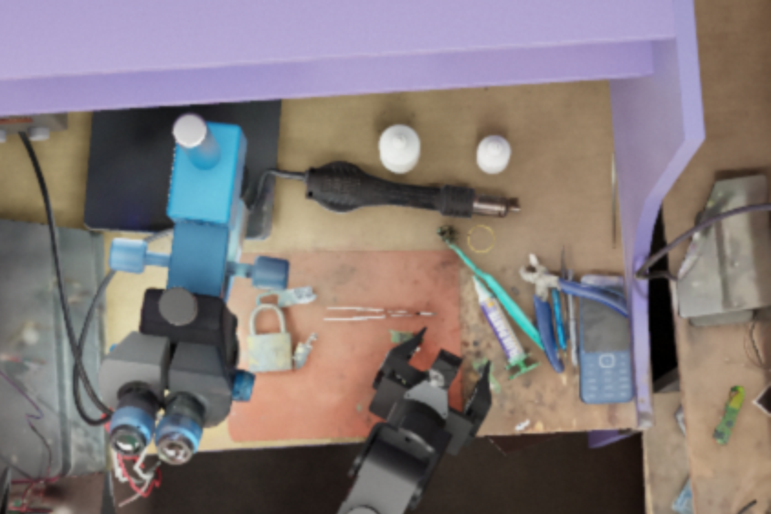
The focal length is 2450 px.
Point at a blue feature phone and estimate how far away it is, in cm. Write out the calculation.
Position in the image: (607, 364)
Opposite edges: (606, 305), (606, 404)
Span in pixels = 404 - 305 = 99 px
Actual span ≈ 10.3 cm
Depth = focal length × actual span / span in pixels = 2450 × 10.3 / 99 = 254.9 cm
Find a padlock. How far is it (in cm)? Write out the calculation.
Position in the image: (264, 359)
Opposite edges: (266, 302), (271, 370)
Span in pixels = √((271 - 266)² + (370 - 302)²) = 68 px
Actual span ≈ 7.3 cm
Depth = focal length × actual span / span in pixels = 2450 × 7.3 / 68 = 263.0 cm
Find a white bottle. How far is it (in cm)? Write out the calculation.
Position in the image: (406, 160)
Opposite edges: (380, 148), (419, 148)
Span in pixels = 419 - 380 = 39 px
Actual span ≈ 4.1 cm
Depth = focal length × actual span / span in pixels = 2450 × 4.1 / 39 = 257.6 cm
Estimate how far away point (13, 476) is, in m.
2.56
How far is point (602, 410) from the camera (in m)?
2.57
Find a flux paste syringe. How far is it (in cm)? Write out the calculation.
Position in the image: (516, 355)
Opposite edges: (475, 288), (519, 361)
Span in pixels = √((519 - 475)² + (361 - 288)²) = 85 px
Actual span ≈ 9.0 cm
Depth = focal length × actual span / span in pixels = 2450 × 9.0 / 85 = 259.4 cm
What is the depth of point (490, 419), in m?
2.57
